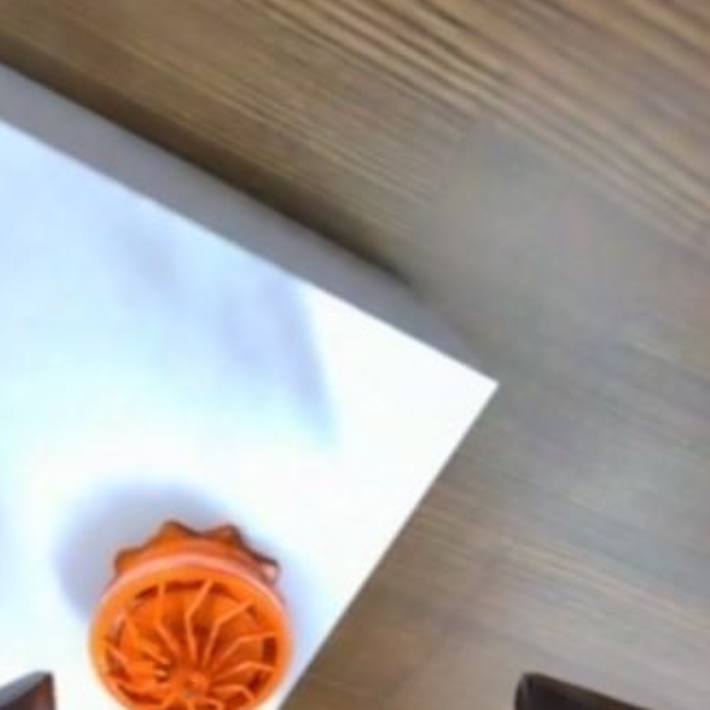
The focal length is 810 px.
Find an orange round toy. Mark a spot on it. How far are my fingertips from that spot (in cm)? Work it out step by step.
Where the fingertips would meet: at (285, 704), depth ≈ 16.3 cm
Orange round toy: at (157, 639), depth ≈ 20.2 cm
Forward = object depth - fingertip depth = 20.2 - 16.3 = 3.9 cm
Right of the fingertips ≈ -3.1 cm
Down from the fingertips ≈ -0.1 cm
Straight-line distance = √(forward² + right² + down²) = √(3.9² + (-3.1)² + (-0.1)²) = 5.0 cm
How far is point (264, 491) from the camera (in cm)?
21.4
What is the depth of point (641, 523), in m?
0.331
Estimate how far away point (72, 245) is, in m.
0.189
